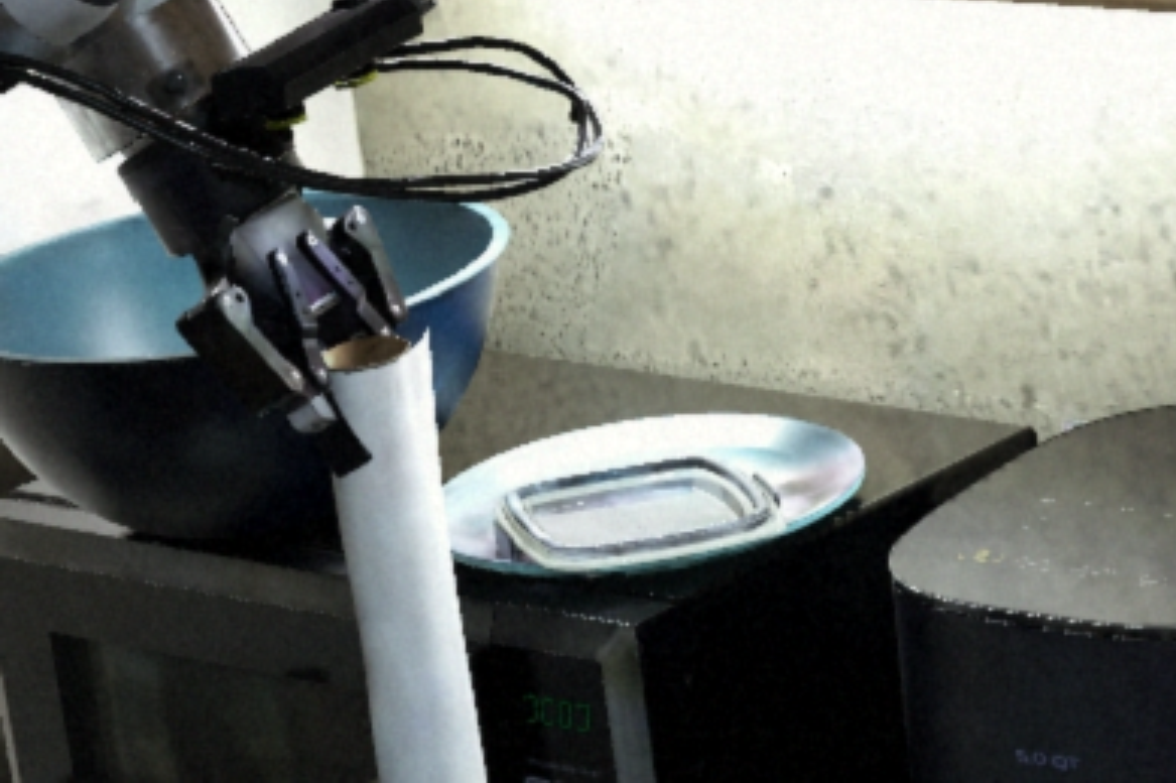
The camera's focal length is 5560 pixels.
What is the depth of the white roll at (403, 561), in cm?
259.1
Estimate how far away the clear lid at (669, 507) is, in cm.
273.1
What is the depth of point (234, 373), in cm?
250.3
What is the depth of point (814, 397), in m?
2.944
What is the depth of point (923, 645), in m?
2.619
